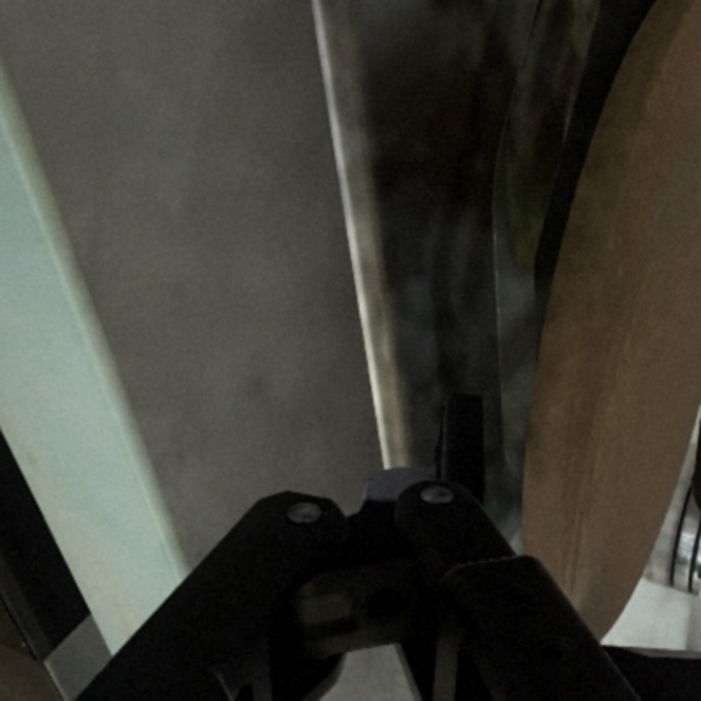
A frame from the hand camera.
Prompt: Please state the horizontal and vertical adjustment that aligns the gripper's axis with the brown round board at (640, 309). Reply in plain English.
Response: 17 mm right and 14 mm up to line up with the brown round board.

Prompt: displacement to pixel (442, 14), fingertip origin, gripper axes
Tell me briefly.
Response: Approximately 30 mm left, 79 mm up and 51 mm forward.

Prompt: Along the tool's pointing axis, how far past the tip is the brown round board? Tell me briefly.
Response: 38 mm or so.

Prompt: Fingertips to pixel (482, 374): how far? Tell me briefly.
Response: It's 87 mm.

